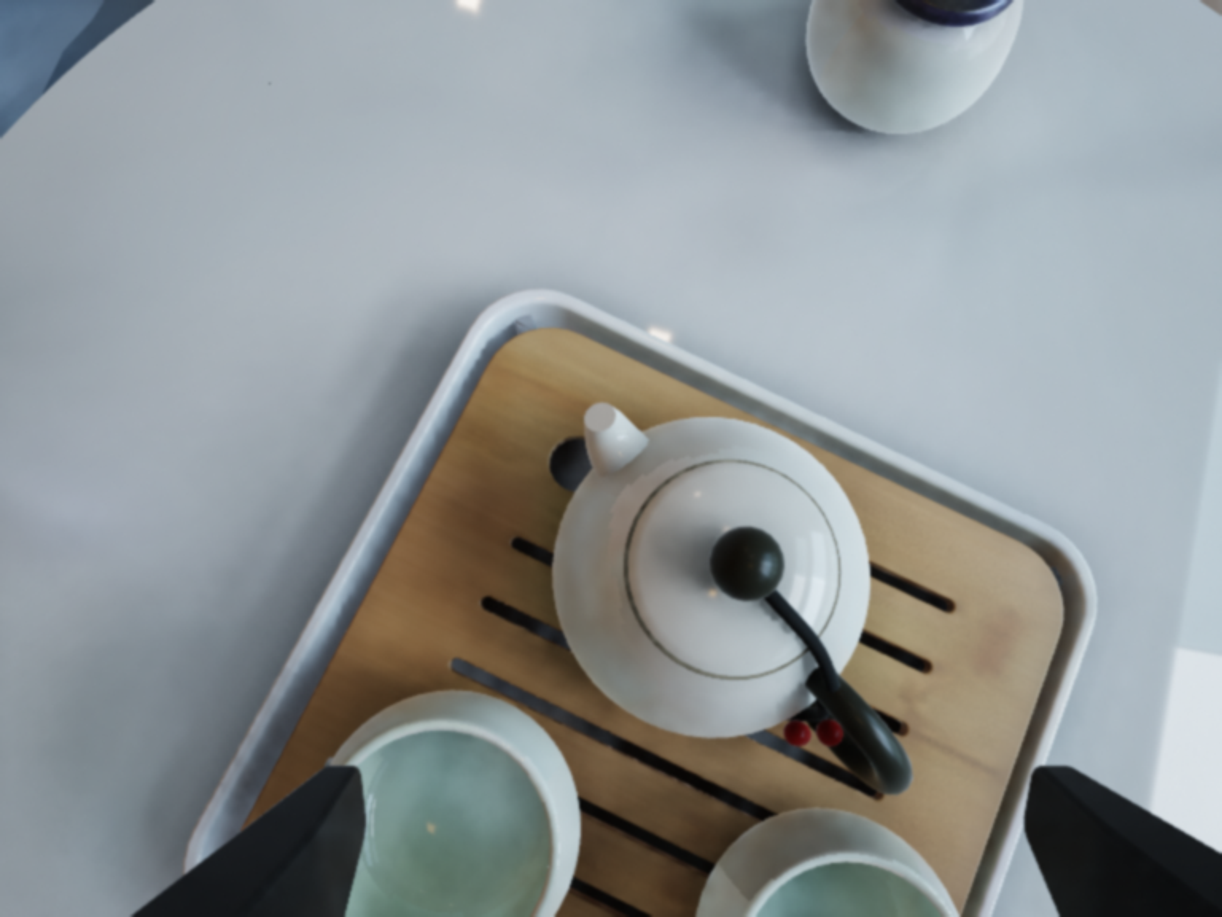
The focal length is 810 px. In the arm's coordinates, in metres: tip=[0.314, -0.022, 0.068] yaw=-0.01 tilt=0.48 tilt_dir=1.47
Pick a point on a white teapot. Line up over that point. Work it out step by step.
White teapot: pixel (702, 714)
Where the gripper would land: (636, 709)
Gap right in the picture ~ 0.015 m
Gap up in the picture ~ 0.000 m
Picture right, in the arm's axes = (cos(yaw), sin(yaw)) = (cos(-0.01), sin(-0.01)) = (1.000, -0.010)
Picture up, in the arm's axes = (-sin(yaw), cos(yaw)) = (0.010, 1.000)
Move = gap right * picture right + gap up * picture up = 0.015 * (1.000, -0.010) + 0.000 * (0.010, 1.000) = (0.015, 0.000) m
Goal = tip + move = (0.314, -0.022) + (0.015, 0.000) = (0.329, -0.022) m
Distance to move = sqrt(0.015**2 + 0.000**2) = 0.015 m
Lined up before the move (within 0.02 m)? 0.015 < 0.02, so yes
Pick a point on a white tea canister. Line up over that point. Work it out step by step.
White tea canister: pixel (861, 56)
Where the gripper would land: (636, 709)
Gap right in the picture ~ 0.074 m
Gap up in the picture ~ 0.196 m
Picture right, in the arm's axes = (cos(yaw), sin(yaw)) = (cos(-0.01), sin(-0.01)) = (1.000, -0.010)
Picture up, in the arm's axes = (-sin(yaw), cos(yaw)) = (0.010, 1.000)
Move = gap right * picture right + gap up * picture up = 0.074 * (1.000, -0.010) + 0.196 * (0.010, 1.000) = (0.076, 0.195) m
Goal = tip + move = (0.314, -0.022) + (0.076, 0.195) = (0.390, 0.173) m
Distance to move = sqrt(0.076**2 + 0.195**2) = 0.209 m
Lined up before the move (within 0.02 m)? 0.209 >= 0.02, so no
